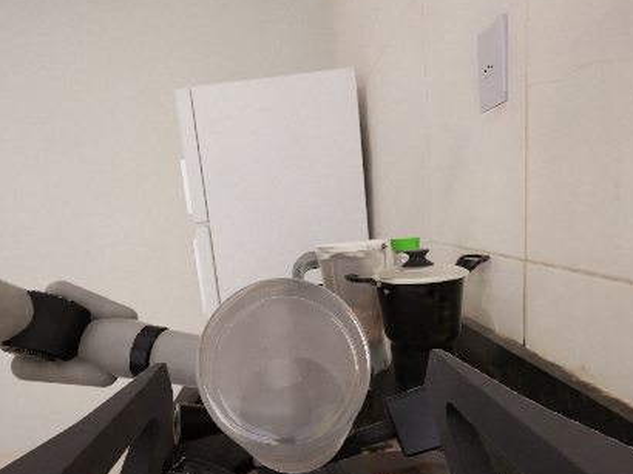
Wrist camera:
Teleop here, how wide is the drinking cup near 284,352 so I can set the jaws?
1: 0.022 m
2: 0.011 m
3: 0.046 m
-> 3
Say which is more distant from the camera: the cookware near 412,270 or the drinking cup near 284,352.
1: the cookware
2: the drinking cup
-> 1
